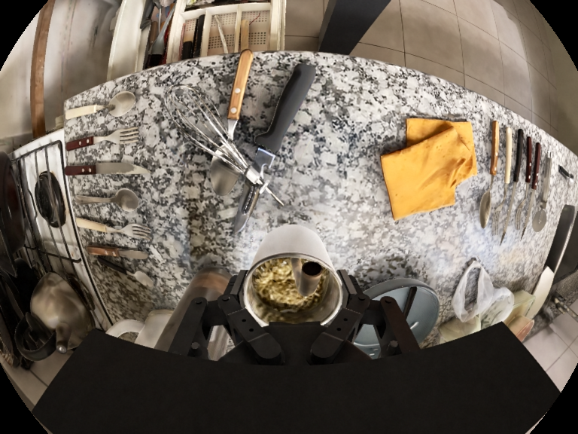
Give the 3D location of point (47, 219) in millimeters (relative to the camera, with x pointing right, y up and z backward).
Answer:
(-513, -6, -271)

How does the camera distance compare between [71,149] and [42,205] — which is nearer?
[71,149]

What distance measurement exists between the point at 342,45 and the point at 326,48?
0.088 meters

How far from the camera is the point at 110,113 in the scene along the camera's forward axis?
22.1 centimetres

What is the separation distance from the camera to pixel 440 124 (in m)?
0.233

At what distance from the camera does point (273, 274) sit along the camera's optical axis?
0.575 feet

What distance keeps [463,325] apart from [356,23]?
2.989 feet

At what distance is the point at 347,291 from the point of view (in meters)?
0.151

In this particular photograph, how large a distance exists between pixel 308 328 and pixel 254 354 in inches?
1.42

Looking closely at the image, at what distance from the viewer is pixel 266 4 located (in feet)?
0.921

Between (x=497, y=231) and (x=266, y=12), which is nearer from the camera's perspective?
(x=497, y=231)

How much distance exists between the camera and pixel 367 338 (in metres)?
0.344

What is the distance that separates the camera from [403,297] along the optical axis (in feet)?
1.034

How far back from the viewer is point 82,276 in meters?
0.364

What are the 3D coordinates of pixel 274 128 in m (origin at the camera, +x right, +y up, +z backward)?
(-0.016, 0.095, -0.226)

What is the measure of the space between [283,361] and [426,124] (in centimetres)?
29.7
